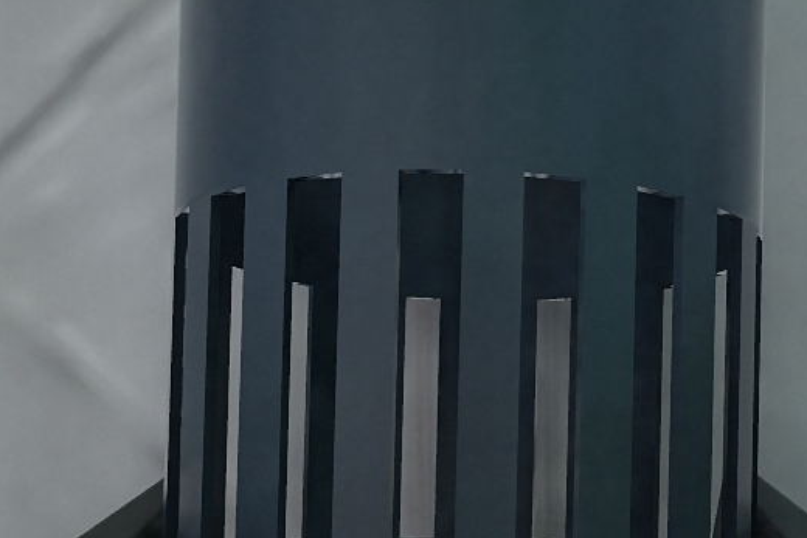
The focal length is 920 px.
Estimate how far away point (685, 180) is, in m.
0.084
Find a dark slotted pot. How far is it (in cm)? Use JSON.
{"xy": [498, 200], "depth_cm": 7.7}
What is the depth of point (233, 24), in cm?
8.7
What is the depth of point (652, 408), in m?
0.127
